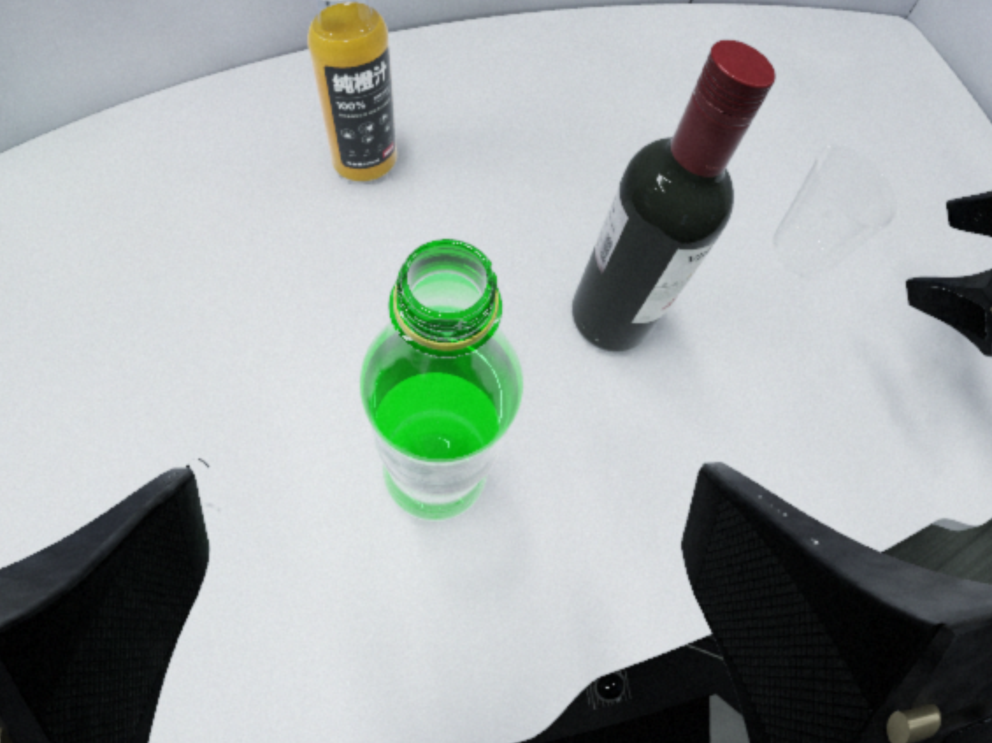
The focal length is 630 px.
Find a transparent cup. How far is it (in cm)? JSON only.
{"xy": [855, 190], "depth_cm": 39.2}
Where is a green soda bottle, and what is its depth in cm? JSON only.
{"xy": [455, 415], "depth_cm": 21.2}
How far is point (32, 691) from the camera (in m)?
0.061
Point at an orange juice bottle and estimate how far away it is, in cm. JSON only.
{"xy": [364, 113], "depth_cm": 40.4}
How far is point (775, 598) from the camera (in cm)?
8.5
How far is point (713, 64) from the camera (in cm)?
21.0
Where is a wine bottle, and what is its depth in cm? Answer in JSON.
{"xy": [659, 223], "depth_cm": 28.5}
